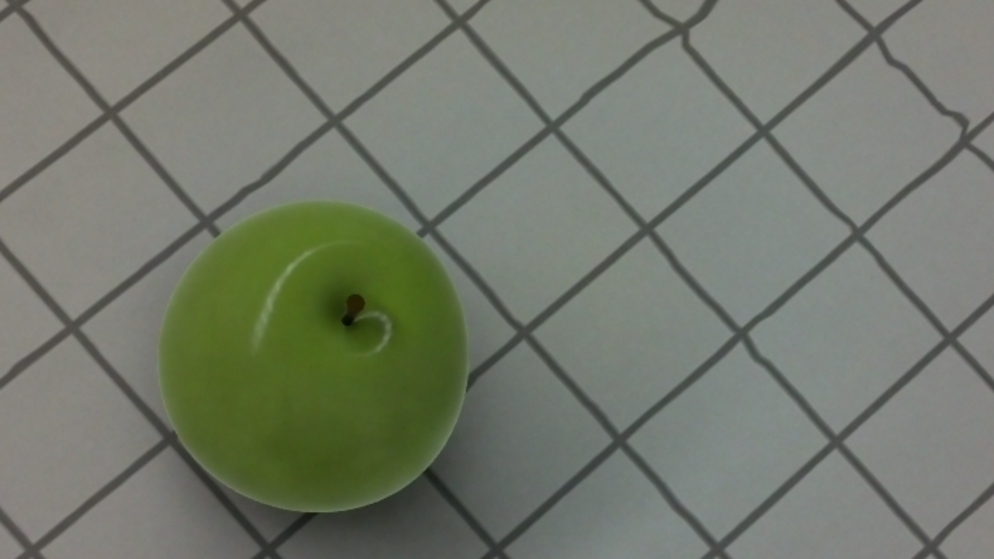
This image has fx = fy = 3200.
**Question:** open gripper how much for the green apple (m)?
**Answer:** Close to 0.079 m.

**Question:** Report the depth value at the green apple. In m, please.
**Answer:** Looks like 0.787 m.

